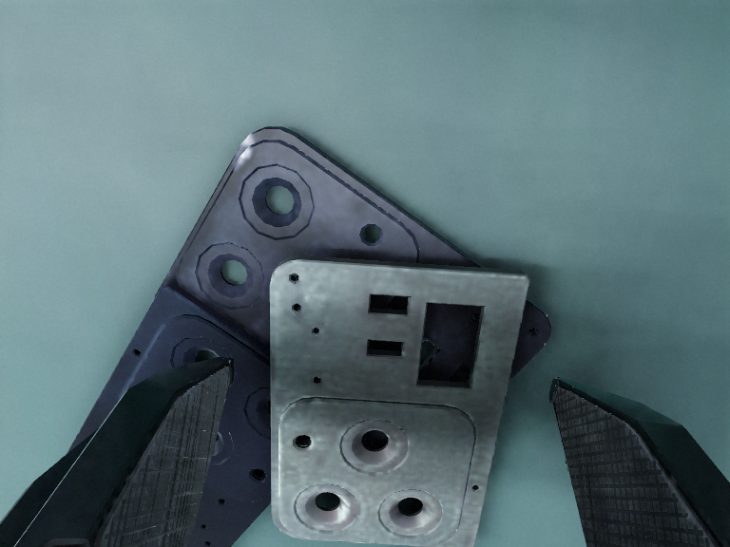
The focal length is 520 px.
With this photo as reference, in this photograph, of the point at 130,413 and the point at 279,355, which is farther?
the point at 279,355

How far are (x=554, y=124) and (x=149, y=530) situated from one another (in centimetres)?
9.2

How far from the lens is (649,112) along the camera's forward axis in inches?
3.67

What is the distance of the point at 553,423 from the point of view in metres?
0.12

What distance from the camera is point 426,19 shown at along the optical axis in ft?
0.30

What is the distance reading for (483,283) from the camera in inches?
3.94

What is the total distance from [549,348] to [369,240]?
4.6 centimetres

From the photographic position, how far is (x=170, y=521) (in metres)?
0.07

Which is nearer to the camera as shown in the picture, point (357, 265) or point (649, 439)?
point (649, 439)

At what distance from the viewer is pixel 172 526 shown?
0.244 ft

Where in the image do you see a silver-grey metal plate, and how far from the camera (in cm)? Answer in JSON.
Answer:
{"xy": [455, 476], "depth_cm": 11.8}

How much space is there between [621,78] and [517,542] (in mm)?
111

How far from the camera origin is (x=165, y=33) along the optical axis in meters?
0.10

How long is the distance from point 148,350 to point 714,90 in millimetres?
125

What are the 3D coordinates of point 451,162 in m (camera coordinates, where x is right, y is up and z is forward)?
(0.017, 0.022, 0.101)

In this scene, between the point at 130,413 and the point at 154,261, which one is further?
the point at 154,261

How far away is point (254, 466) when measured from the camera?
0.414 ft

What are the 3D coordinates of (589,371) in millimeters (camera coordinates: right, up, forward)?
(49, -21, 113)
